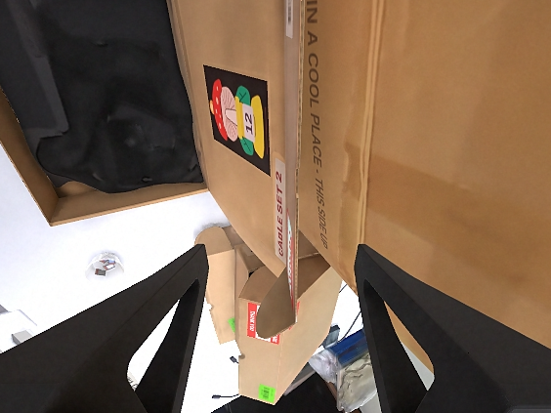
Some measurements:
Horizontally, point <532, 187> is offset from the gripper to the right.
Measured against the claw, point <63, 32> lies left.
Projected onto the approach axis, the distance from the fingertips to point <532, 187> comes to 0.7 in.
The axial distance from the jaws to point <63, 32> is 10.8 in.
